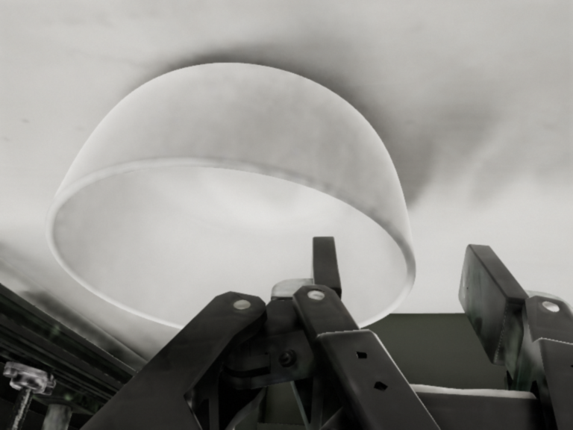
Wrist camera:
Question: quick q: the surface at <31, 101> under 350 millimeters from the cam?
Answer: yes

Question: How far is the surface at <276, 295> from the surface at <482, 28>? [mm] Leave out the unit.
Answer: 92

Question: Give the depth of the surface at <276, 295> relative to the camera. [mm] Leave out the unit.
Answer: 132

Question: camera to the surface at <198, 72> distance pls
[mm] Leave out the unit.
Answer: 136

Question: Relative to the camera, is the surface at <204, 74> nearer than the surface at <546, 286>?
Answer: yes

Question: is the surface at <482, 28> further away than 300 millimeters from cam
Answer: no

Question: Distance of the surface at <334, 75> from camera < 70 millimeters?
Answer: no

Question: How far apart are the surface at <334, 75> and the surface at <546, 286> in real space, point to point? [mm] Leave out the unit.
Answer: 175

